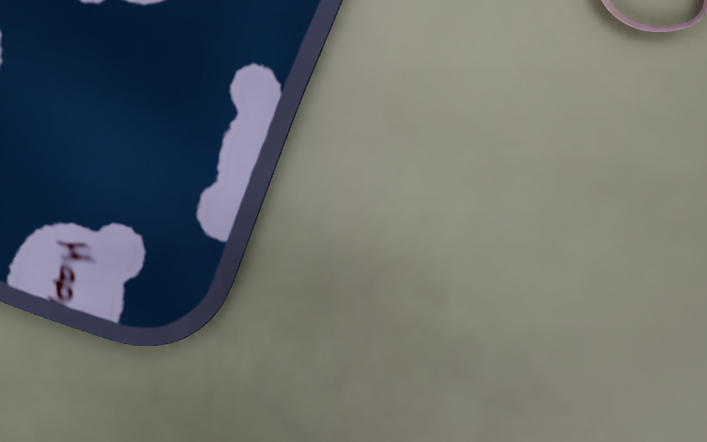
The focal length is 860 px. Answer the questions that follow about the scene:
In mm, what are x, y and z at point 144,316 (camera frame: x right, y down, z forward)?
(-92, 42, 372)

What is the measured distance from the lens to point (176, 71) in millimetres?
362

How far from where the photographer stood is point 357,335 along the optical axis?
0.389 m

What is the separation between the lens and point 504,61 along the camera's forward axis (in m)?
0.382

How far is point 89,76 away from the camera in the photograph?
35.8cm

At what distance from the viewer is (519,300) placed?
39.5cm

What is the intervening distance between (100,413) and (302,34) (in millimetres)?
191

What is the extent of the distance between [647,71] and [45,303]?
285 mm

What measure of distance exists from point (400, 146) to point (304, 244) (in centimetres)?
6.1

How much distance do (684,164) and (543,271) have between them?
0.262 ft

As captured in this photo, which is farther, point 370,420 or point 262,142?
point 370,420

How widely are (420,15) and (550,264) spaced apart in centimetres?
12.7

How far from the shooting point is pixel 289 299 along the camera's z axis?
38.3cm

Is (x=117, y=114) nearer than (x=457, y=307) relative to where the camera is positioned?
Yes

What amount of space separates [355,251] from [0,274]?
15.5 cm

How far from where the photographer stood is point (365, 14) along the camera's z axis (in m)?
0.373

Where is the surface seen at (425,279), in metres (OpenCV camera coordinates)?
(0.032, 0.026, 0.389)

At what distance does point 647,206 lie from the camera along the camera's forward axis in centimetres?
39.7

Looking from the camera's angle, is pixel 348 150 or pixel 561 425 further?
pixel 561 425

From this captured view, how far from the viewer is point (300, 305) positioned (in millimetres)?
384

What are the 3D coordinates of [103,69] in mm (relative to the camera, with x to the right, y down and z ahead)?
(-106, -64, 359)
